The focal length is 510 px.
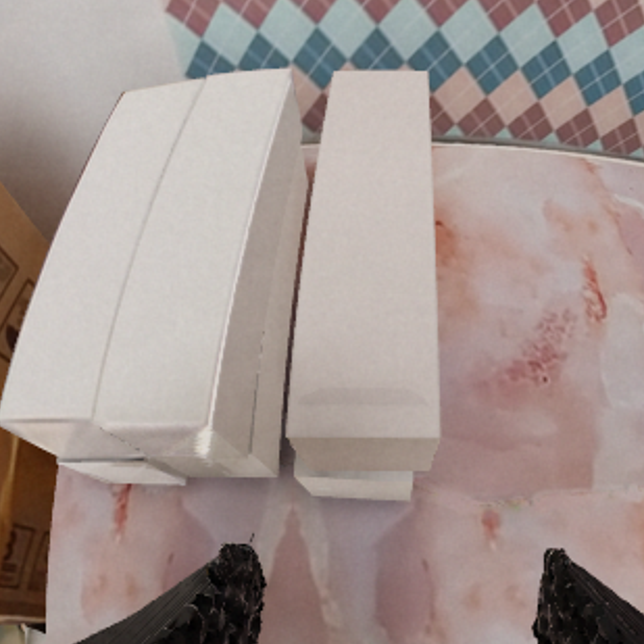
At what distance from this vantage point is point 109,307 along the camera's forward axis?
0.16 metres

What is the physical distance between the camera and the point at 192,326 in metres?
0.15

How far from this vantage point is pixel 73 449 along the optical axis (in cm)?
16.8

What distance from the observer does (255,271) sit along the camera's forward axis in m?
0.18

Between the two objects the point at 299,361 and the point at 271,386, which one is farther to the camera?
the point at 271,386

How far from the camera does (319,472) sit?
0.538ft

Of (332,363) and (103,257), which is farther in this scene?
(103,257)

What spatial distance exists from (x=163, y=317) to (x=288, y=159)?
0.10 metres

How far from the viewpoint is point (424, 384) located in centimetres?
13.1

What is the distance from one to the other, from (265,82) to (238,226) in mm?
84

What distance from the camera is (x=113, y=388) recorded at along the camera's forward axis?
14.5cm

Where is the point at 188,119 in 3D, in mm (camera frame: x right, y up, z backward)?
(-59, 87, -201)

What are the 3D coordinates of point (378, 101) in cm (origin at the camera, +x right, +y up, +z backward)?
(1.9, 9.0, -19.1)

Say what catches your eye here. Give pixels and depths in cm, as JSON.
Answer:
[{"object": "white box", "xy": [382, 155], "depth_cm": 17.5}]

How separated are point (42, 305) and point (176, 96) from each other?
0.11 m

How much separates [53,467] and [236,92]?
0.28m

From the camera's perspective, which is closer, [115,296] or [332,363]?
[332,363]

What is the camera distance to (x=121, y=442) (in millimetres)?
159
